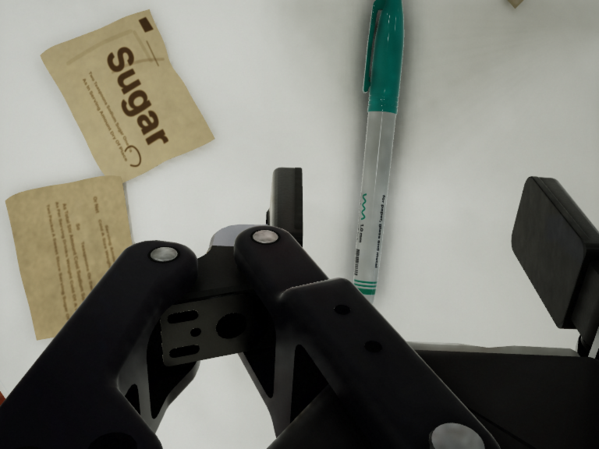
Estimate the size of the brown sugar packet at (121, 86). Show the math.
True size ≈ 6.2 cm
Endpoints: (93, 31), (161, 163)
Apparent size = √((161 − 93)² + (163 − 31)²) = 148 px
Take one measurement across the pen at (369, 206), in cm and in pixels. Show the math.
True size ≈ 1.1 cm
Endpoints: (359, 206), (386, 208)
Apparent size = √((386 − 359)² + (208 − 206)²) = 27 px
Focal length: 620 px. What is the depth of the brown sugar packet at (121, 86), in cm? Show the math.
Distance = focal length × true size / apparent size = 620 × 6.2 / 148 = 26.0 cm
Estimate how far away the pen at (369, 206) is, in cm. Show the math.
Distance = focal length × true size / apparent size = 620 × 1.1 / 27 = 25.3 cm
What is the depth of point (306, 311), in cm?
9.2
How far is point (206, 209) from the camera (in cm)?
26.6
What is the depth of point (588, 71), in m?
0.272
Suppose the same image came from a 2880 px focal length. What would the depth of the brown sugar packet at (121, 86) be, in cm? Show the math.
Distance = focal length × true size / apparent size = 2880 × 6.2 / 148 = 120.6 cm
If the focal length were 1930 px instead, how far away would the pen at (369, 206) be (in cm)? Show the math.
Distance = focal length × true size / apparent size = 1930 × 1.1 / 27 = 78.6 cm
